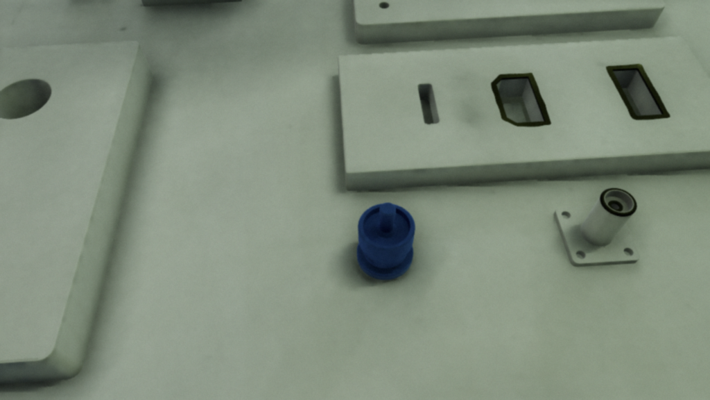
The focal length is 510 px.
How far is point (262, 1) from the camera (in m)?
0.202
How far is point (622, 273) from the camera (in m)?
0.132
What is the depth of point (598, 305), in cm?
12.7
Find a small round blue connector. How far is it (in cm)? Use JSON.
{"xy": [382, 262], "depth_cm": 12.7}
